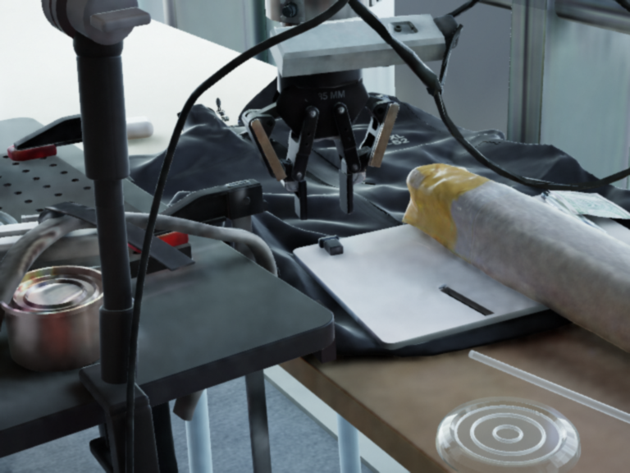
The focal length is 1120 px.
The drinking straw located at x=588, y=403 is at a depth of 79.7 centimetres.
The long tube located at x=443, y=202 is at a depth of 100.2 centimetres.
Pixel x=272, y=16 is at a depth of 92.7 centimetres.
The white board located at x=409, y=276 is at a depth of 97.7 centimetres.
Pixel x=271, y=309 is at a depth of 74.0 centimetres.
